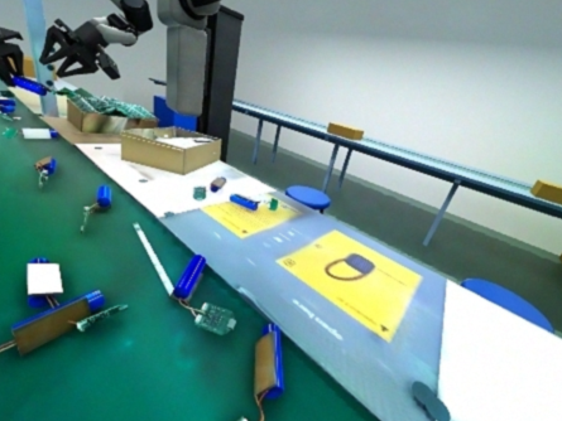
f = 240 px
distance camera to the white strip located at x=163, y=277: 13.6 inches
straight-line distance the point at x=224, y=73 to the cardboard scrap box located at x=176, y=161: 20.0 inches
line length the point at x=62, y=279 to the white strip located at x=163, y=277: 4.4 inches
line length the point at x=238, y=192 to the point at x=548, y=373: 24.2 inches
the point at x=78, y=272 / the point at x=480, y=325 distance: 22.5 inches
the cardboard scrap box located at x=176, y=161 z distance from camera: 25.2 inches
